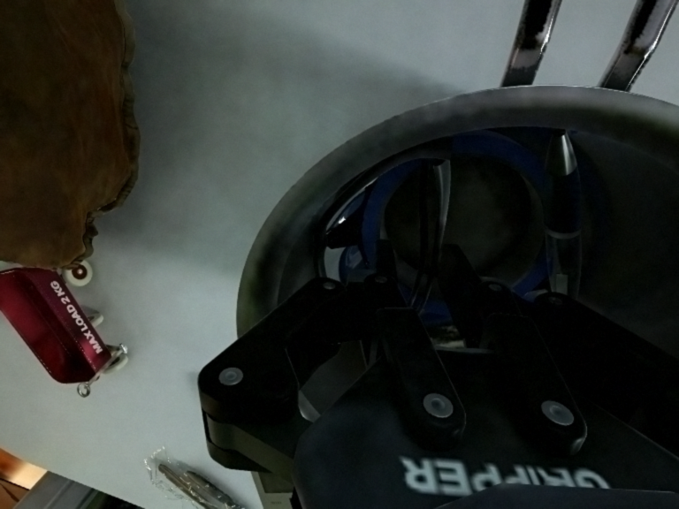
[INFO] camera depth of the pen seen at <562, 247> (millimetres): 140
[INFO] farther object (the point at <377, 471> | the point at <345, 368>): point at <345, 368>
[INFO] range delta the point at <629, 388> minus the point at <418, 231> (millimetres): -95
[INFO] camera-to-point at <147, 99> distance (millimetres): 216
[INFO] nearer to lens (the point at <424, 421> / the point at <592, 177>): point at <424, 421>
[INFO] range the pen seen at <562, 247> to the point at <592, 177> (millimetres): 59
